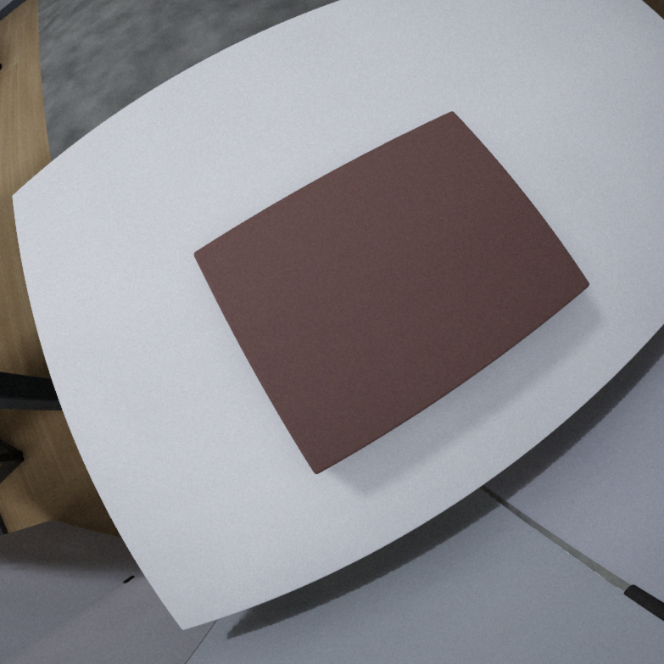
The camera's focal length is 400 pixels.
For the spot at (205, 86) versus the brown rectangular slab seen at (388, 283), the deeper object is the spot at (205, 86).
The distance from the camera to the spot at (616, 94) is 39.2 cm.
The 3D distance between the spot at (205, 86) and the spot at (522, 7) comes to 51.3 cm.
Seen from the camera, the spot at (604, 315) lies at a depth of 35.2 cm.
Relative to the camera, the spot at (614, 80) sits at a depth of 39.6 cm.
The distance from the camera to the spot at (44, 562) is 72.3 cm.
Comparing the spot at (522, 7) and the spot at (449, 379), the more distant object is the spot at (522, 7).
